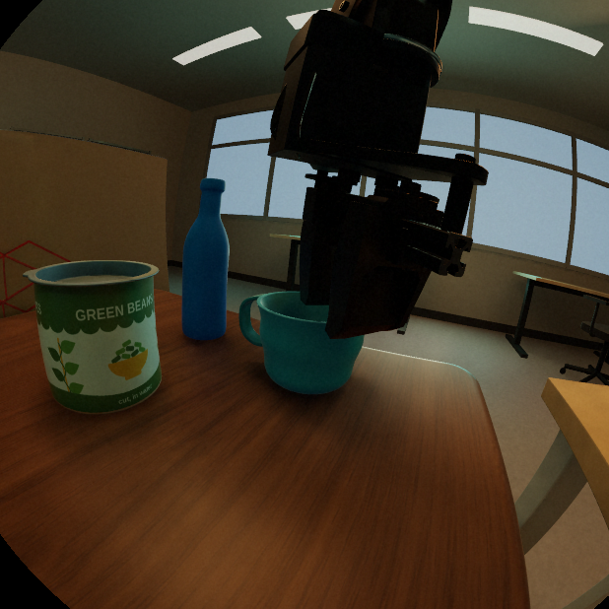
Please identify which of the blue bottle @ (213, 245) and pixel (475, 443) is nearest the camera.

pixel (475, 443)

Let me check the distance from pixel (475, 443) to pixel (133, 186).

about 384 mm

Give me the range from the camera to pixel (376, 312).

about 95 mm

What's the camera depth reading for pixel (90, 346)?

about 86 mm

